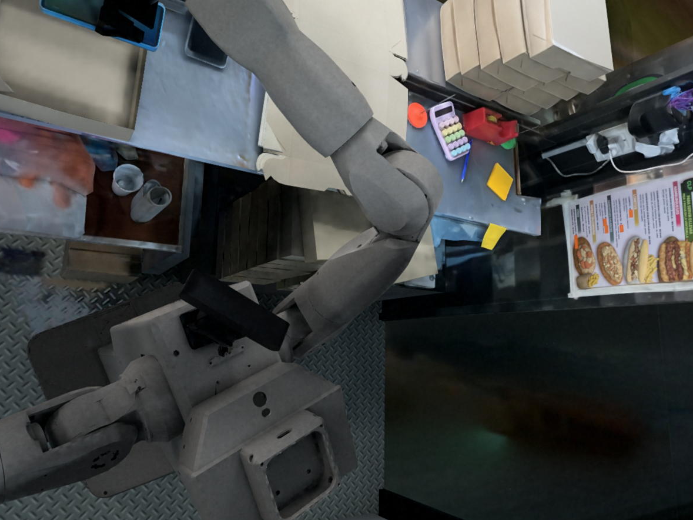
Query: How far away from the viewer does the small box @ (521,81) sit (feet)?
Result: 4.2
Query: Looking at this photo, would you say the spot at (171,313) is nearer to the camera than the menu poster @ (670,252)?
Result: Yes
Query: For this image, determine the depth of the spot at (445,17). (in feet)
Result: 4.5
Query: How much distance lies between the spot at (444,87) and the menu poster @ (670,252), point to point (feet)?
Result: 2.5
